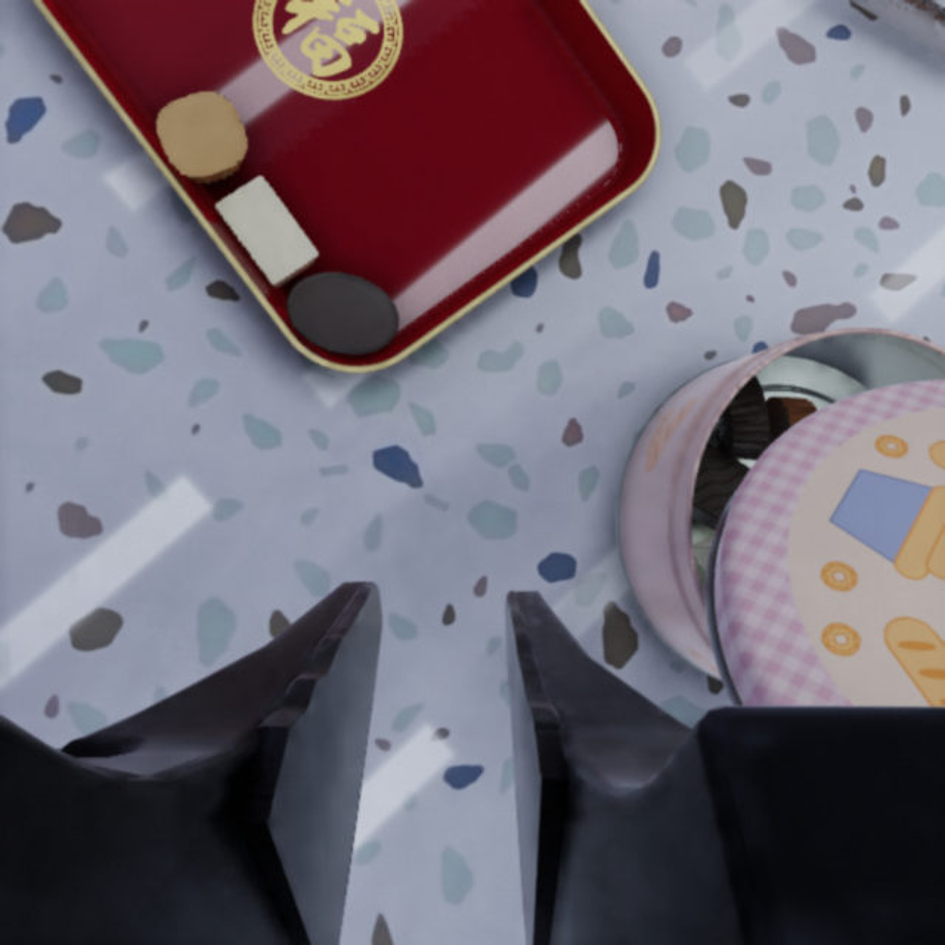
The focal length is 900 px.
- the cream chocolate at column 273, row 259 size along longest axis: 3.6 centimeters
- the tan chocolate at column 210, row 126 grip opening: 2.9 centimeters
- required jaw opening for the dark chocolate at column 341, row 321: 3.9 centimeters
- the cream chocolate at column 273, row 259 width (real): 2.0 centimeters
